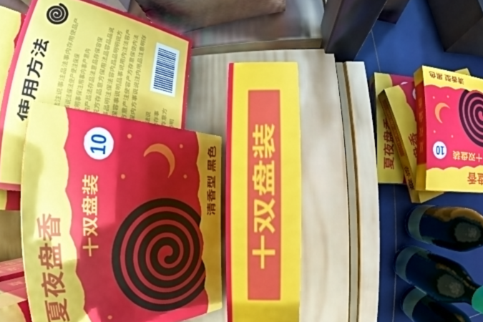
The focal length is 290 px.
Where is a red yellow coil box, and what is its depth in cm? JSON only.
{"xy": [252, 126], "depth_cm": 8.8}
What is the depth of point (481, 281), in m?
0.288
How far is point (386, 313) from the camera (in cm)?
29.3
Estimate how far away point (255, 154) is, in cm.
8.6
